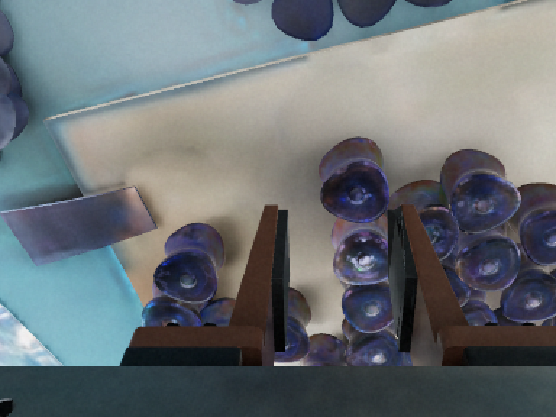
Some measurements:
The glossy purple flared cylinder seen at column 348, row 178 appears at a camera distance of 18.9 cm.
Comparing how far the spot at pixel column 93, row 403 and the dark purple flat strip seen at column 42, row 229 are from the camera, the nearer is the spot at pixel column 93, row 403.
The range from the camera to the dark purple waisted spool seen at column 199, row 257 is 20.8 cm.
The spot at pixel column 329, row 154 is at a depth of 20.5 cm.
